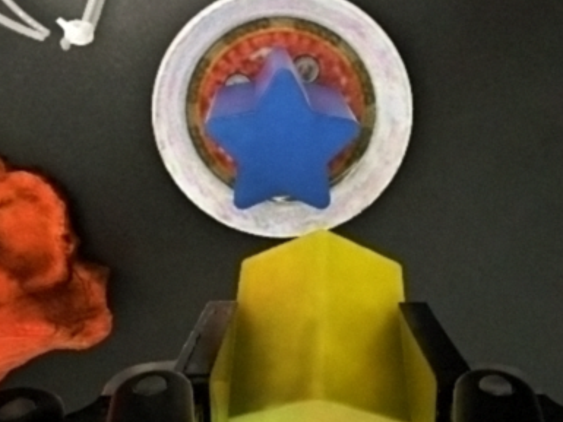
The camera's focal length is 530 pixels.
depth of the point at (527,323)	0.24 metres
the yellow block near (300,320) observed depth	0.11 metres
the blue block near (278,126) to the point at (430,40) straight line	0.07 metres
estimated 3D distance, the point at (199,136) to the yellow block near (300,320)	0.10 metres
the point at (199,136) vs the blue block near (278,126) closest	the blue block near (278,126)
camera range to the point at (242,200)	0.16 metres
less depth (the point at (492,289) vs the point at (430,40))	the point at (430,40)
